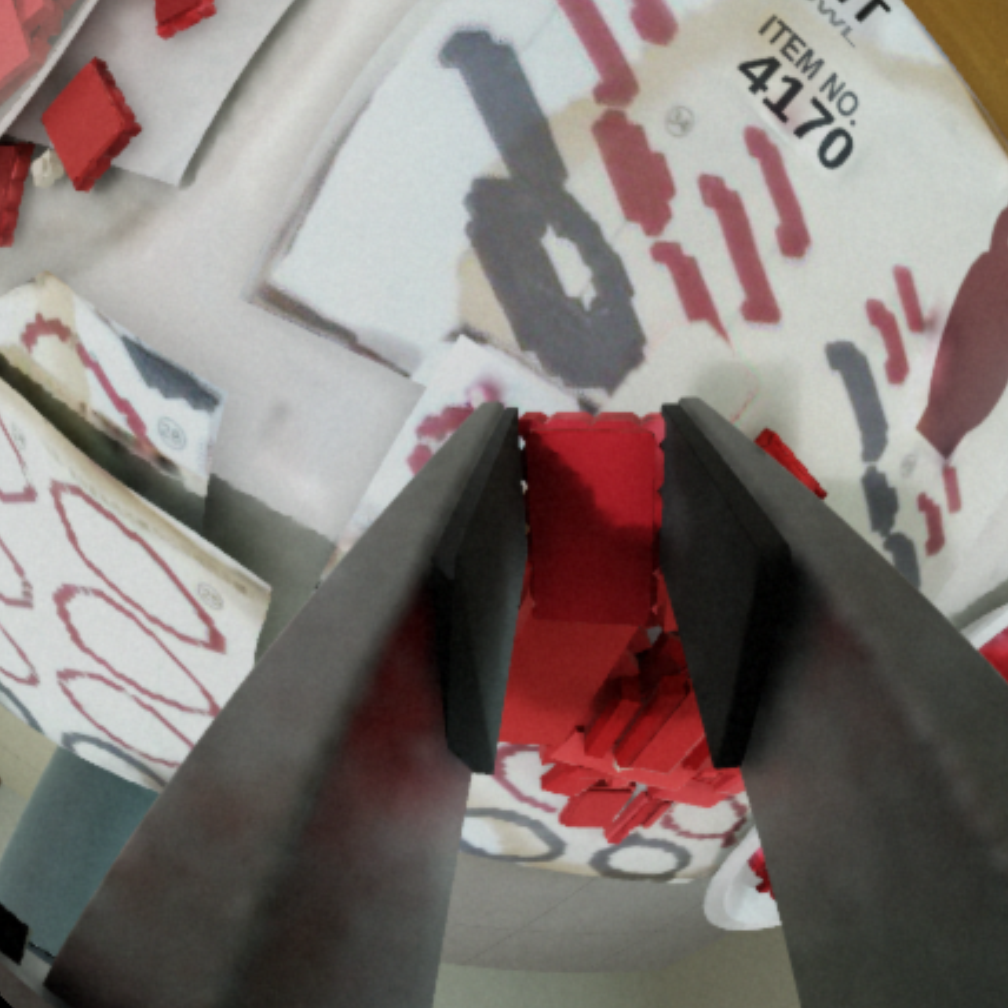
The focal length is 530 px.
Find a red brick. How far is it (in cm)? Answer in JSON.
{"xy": [585, 549], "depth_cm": 9.1}
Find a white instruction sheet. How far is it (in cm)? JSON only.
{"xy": [641, 43], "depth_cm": 10.2}
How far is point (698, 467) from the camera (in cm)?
6.1
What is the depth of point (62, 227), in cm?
9.0
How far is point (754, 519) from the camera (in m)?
0.04
